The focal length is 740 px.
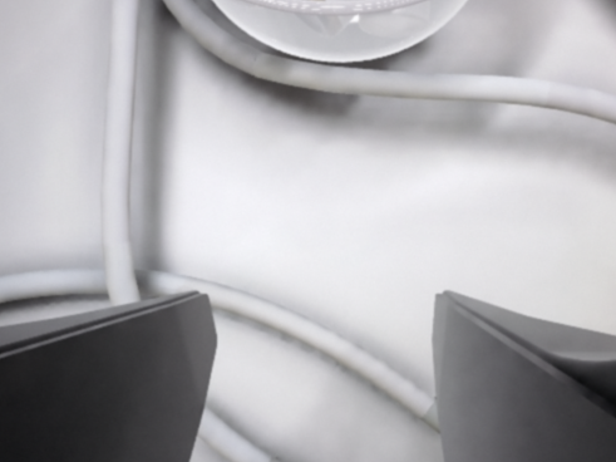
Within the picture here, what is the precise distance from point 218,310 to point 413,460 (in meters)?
0.07

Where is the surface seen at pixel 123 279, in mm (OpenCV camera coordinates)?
(-48, 13, 198)

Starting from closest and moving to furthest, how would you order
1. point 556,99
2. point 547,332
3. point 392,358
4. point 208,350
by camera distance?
point 547,332
point 208,350
point 556,99
point 392,358

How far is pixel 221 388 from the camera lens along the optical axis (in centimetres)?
22.4

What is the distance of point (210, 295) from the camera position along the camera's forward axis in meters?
0.22

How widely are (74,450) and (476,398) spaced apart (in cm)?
3.9

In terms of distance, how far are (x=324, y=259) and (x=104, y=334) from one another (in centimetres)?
15.2

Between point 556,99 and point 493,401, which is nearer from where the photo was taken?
point 493,401

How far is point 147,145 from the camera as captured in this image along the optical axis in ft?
0.76

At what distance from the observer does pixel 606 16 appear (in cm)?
22.5

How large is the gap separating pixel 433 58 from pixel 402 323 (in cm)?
8.3

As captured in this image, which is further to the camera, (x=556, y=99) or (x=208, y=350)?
(x=556, y=99)

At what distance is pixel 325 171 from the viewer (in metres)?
0.23

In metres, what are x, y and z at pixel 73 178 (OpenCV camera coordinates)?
(-0.071, -0.016, 0.232)

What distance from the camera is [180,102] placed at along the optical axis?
0.759 feet

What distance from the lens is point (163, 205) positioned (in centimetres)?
22.9

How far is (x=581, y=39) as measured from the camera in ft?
0.74
